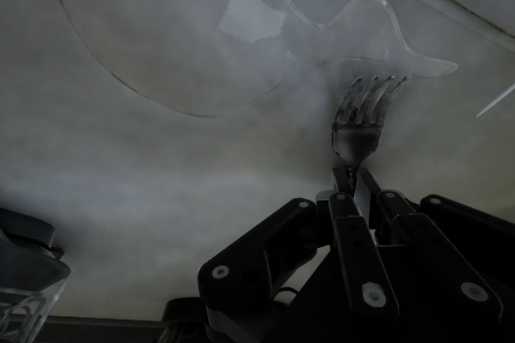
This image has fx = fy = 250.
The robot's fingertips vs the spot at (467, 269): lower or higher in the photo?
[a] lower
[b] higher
[b]

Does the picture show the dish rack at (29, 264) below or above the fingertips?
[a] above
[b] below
[b]

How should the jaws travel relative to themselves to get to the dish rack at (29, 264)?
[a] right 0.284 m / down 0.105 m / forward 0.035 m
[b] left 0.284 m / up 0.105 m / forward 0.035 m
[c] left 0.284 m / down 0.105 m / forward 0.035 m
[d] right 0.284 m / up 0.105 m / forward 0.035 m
[c]

